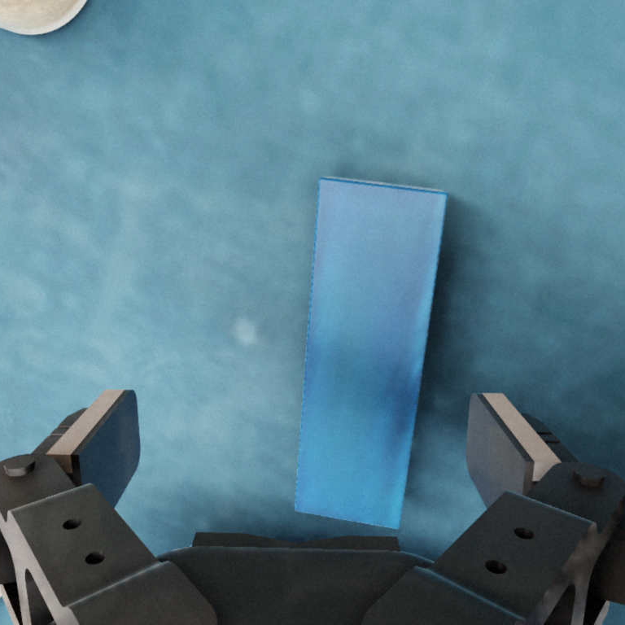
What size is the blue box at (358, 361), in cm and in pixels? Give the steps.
Real size ≈ 15.8 cm
Opposite edges: (336, 518), (384, 182)
Apparent size = sqrt((384 - 336)^2 + (518 - 182)^2) = 339 px
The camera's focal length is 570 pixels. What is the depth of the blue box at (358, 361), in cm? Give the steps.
Distance = focal length * real size / apparent size = 570 * 15.8 / 339 = 26.6 cm
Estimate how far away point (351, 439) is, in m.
0.263
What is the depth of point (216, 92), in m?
0.276
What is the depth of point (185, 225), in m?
0.296
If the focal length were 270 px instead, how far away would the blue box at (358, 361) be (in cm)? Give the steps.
Distance = focal length * real size / apparent size = 270 * 15.8 / 339 = 12.6 cm
